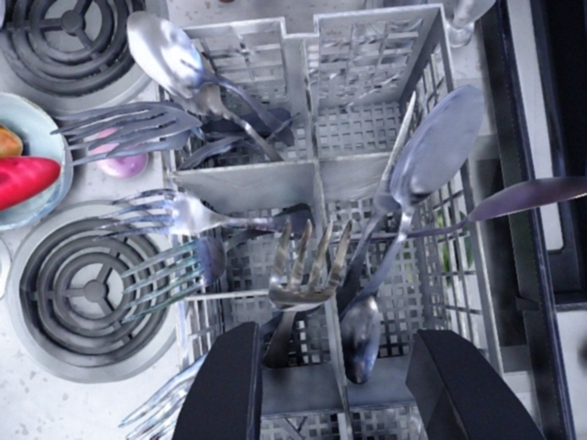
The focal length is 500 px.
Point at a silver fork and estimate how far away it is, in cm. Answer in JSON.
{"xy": [293, 302], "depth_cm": 22.5}
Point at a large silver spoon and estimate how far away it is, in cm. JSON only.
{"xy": [167, 68], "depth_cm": 22.8}
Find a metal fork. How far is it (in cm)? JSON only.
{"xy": [187, 119], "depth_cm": 21.1}
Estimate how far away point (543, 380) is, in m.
0.32
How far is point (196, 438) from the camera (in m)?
0.11
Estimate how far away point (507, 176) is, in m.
0.34
